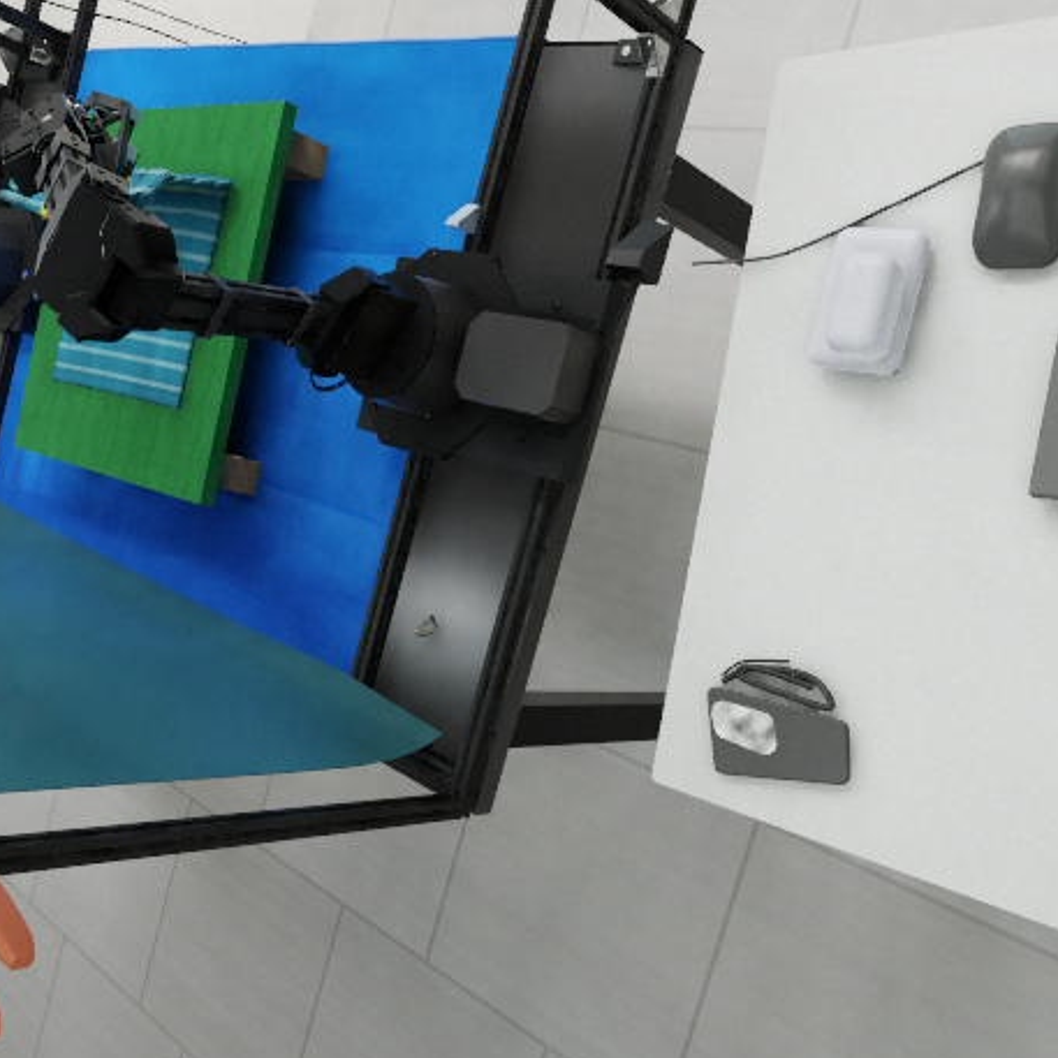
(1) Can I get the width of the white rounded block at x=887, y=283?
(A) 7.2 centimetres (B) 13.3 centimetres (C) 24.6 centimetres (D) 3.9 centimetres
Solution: A
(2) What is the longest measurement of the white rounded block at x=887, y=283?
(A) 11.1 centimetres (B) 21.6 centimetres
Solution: A
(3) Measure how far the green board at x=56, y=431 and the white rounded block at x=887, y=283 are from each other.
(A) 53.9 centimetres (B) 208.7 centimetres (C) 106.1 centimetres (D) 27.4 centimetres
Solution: C
